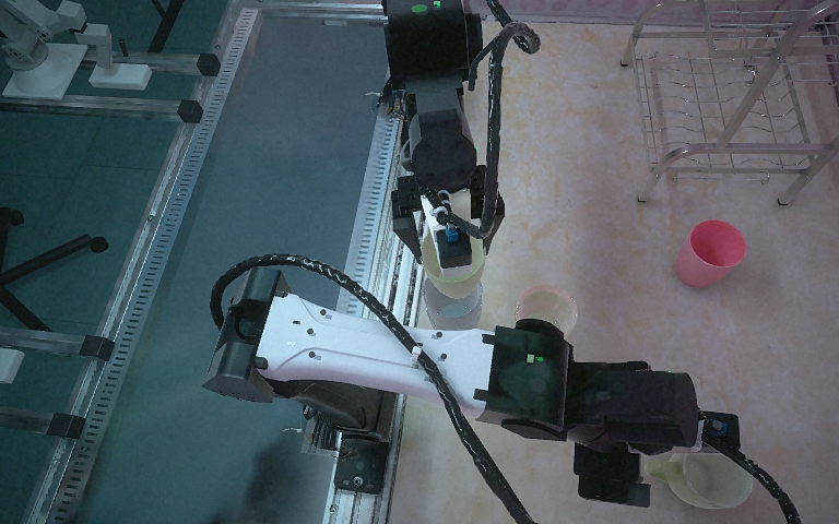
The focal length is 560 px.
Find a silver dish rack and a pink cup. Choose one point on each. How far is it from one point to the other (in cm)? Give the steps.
Silver dish rack: pixel (823, 153), depth ≈ 80.5 cm
Pink cup: pixel (701, 266), depth ≈ 80.7 cm
Offset across the image ≈ 24.0 cm
Depth offset = 80.7 - 80.5 = 0.2 cm
Distance = √(offset across the image² + depth offset²) = √(24.0² + 0.2²) = 24.0 cm
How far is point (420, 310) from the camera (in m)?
0.909
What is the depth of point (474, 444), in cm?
38.8
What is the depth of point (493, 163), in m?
0.386
